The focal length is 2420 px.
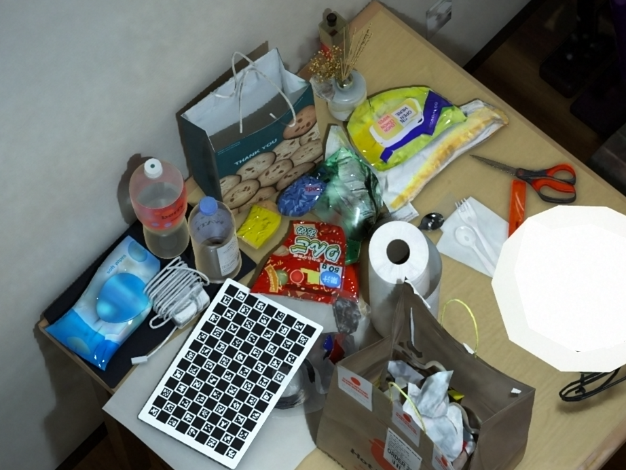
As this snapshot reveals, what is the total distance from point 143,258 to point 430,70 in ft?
2.14

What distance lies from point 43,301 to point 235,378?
1.249ft

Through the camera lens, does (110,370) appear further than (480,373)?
Yes

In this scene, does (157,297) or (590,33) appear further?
(590,33)

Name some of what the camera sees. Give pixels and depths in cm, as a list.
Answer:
- paper bag (257, 113): 438.1 cm
- yellow sweet packet (263, 221): 437.3 cm
- blue wipes pack (126, 279): 431.9 cm
- reed diffuser (347, 85): 439.1 cm
- yellow plastic pack (371, 131): 440.6 cm
- clear bottle (157, 208): 414.3 cm

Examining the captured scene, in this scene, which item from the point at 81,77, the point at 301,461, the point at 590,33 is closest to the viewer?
the point at 81,77

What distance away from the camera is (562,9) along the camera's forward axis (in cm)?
542.2

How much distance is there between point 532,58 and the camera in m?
5.37

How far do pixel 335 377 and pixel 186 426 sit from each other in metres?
0.42

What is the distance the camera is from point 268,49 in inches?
172.03

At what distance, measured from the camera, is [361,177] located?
4.37 m

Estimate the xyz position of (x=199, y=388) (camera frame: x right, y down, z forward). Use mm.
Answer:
(-199, 269, 4241)

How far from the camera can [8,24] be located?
3.54 meters

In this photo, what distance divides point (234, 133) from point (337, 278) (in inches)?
13.25

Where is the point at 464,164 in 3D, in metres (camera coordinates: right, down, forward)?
(0.278, -0.130, 4.430)

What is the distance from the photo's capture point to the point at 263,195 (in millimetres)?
4398

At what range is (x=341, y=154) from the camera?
4.38 meters

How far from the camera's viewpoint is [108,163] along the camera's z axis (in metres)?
4.15
